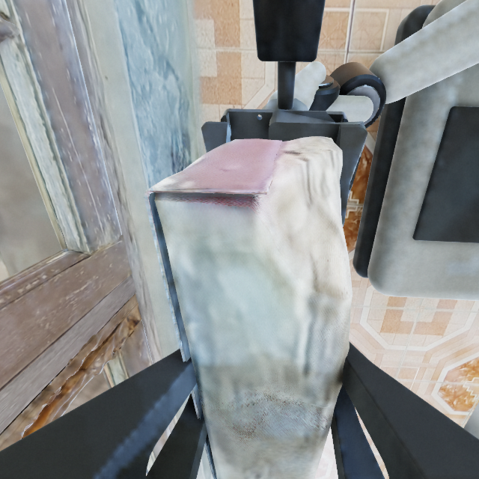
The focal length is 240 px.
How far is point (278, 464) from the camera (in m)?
0.096
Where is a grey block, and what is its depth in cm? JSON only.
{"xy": [227, 310], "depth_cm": 5.8}
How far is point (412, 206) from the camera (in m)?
0.392
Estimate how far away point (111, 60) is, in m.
0.291
